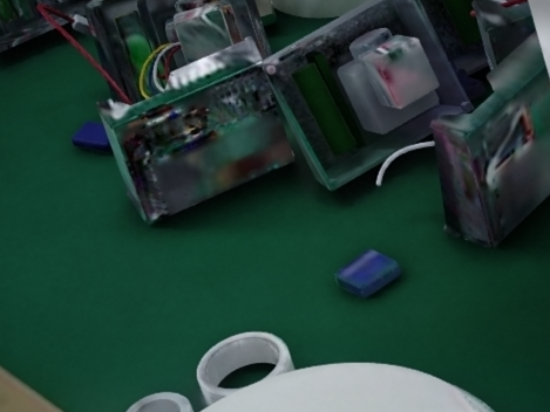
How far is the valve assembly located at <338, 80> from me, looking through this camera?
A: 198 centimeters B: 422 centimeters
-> A
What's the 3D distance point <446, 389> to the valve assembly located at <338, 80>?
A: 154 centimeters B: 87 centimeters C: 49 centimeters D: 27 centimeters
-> D
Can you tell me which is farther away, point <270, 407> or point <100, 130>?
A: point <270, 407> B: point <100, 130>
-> B
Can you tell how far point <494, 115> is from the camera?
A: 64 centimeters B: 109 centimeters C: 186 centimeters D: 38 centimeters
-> C
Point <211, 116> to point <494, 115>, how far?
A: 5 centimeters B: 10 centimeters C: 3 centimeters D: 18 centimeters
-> D
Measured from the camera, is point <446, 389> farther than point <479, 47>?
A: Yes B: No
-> B
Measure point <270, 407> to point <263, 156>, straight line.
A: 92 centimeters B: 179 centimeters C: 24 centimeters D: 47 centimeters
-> C
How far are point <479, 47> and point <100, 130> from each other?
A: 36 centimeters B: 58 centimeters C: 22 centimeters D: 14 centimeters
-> C
